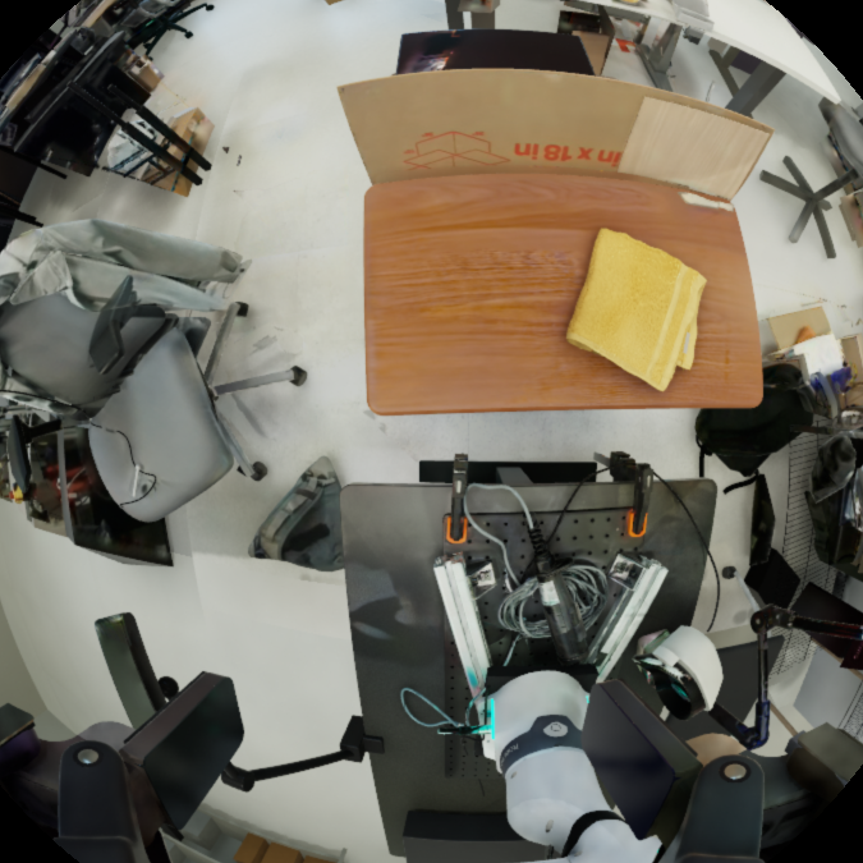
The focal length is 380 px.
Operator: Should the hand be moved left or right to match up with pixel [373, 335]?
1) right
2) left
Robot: 2) left
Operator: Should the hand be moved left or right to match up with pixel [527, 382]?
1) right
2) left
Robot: 1) right
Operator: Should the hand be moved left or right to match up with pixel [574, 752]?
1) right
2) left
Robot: 1) right
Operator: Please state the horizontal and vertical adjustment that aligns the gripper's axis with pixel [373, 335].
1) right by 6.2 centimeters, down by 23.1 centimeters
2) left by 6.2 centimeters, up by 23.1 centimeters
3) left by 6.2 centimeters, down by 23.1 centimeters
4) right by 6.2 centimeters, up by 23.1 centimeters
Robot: 2) left by 6.2 centimeters, up by 23.1 centimeters
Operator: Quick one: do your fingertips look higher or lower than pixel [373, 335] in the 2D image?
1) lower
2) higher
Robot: 1) lower
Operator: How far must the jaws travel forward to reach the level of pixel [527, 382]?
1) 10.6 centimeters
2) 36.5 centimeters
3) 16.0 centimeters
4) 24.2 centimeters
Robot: 2) 36.5 centimeters
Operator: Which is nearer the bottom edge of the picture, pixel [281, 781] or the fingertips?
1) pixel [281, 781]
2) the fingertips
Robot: 1) pixel [281, 781]
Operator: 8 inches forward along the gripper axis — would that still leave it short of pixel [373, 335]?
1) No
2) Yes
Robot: 2) Yes
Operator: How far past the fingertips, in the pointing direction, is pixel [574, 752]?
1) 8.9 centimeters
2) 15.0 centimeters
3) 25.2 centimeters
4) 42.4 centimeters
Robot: 3) 25.2 centimeters
